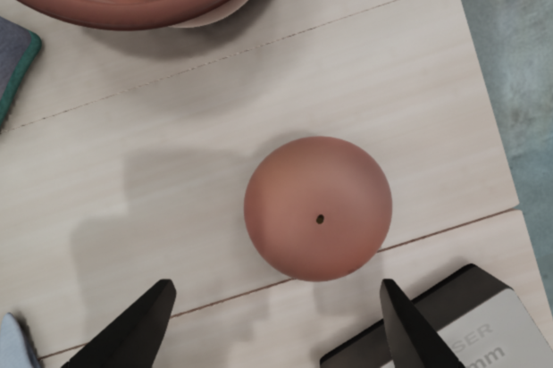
What's the lateral misalignment of the apple at (329, 204) relative to the jaws?
21 millimeters to the right
What's the spacing between the jaw tips and the spot at (334, 3)?
164 millimeters
How much further along its pointing direction must the tool tip go to reach the level of the spot at (22, 355)?
13 millimeters
What's the along-axis gap between the gripper tips and the apple at (329, 204)?
13 millimeters
How much do the fingers need to go left or right to get in line with the spot at (22, 355)?
169 millimeters to the left
